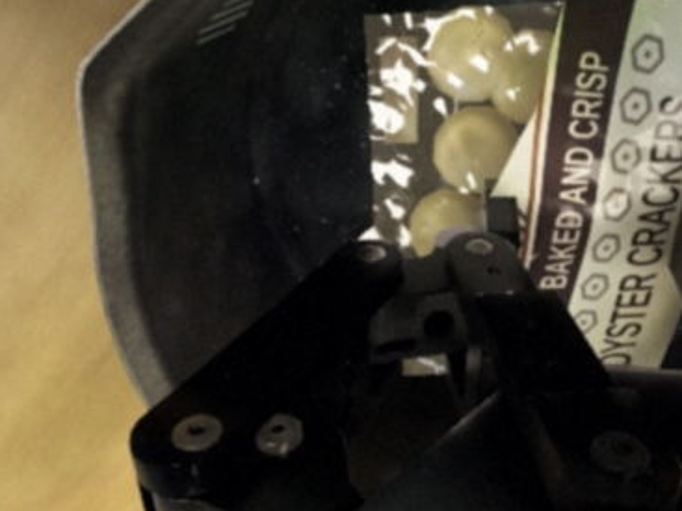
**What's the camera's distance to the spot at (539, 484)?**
Close to 7.7 centimeters.

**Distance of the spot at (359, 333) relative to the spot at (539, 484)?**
Somewhere around 3.9 centimeters.

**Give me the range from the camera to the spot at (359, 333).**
Its depth is about 10.8 centimeters.

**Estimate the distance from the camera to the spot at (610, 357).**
Somewhere near 17.3 centimeters.

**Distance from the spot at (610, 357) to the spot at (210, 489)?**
I'd say 12.2 centimeters.

